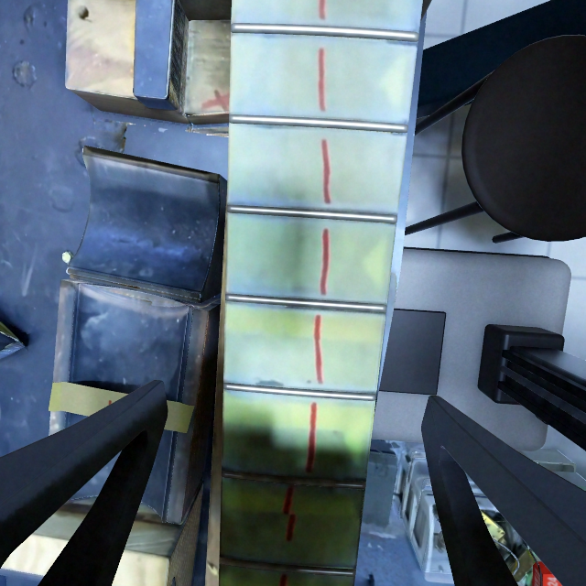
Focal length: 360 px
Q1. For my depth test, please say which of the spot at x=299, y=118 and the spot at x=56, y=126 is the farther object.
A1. the spot at x=56, y=126

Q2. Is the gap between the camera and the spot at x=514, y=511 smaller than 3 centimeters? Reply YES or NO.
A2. NO

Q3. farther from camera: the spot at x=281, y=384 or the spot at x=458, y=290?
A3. the spot at x=458, y=290

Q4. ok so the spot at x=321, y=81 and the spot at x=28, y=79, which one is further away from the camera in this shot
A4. the spot at x=28, y=79

